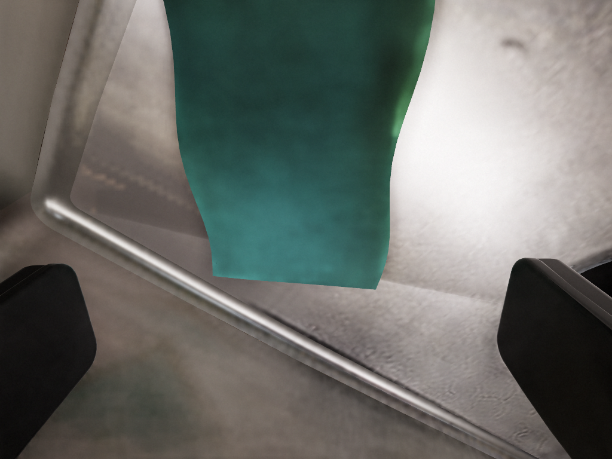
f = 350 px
Along the camera's viewing axis, pixel <176, 78> is 106 millimetres out.
Along the camera's viewing axis, pixel <526, 217> is 139 millimetres out.
Along the camera's viewing axis, pixel <305, 97> is 106 millimetres out.
Along the camera's viewing axis, pixel <353, 363> is 195 millimetres out.
Along the camera's viewing axis, pixel <422, 418> is 211 millimetres out.
